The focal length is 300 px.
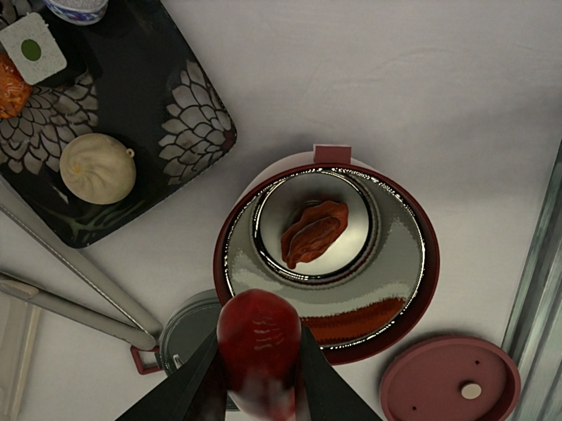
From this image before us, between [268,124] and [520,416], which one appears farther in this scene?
[520,416]

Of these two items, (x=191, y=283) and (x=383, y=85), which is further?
(x=191, y=283)

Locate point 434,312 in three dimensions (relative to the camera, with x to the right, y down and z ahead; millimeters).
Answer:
(159, 106, 308)

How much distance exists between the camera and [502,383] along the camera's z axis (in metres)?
0.33

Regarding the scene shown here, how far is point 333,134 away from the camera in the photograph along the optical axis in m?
0.26

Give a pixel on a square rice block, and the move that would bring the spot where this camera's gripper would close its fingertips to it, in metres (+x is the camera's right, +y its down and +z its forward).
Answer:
(38, 54), offset (-0.171, -0.175, 0.097)

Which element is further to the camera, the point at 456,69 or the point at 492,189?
the point at 492,189

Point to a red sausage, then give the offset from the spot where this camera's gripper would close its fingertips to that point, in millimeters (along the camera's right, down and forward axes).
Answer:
(263, 342), offset (2, -23, -36)

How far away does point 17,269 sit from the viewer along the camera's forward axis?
0.31m

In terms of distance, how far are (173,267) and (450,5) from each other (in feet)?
1.09

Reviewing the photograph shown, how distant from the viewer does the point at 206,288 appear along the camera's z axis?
0.31 meters

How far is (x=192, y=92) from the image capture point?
239 mm

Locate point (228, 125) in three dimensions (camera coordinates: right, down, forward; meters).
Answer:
(-0.041, -0.067, 0.235)

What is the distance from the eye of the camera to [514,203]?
0.27m

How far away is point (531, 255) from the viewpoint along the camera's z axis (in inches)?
11.67

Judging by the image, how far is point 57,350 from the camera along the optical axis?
0.34 m

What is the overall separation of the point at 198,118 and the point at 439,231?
242 millimetres

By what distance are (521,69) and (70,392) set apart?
1.862 feet

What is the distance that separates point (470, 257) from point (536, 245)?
6.9 centimetres
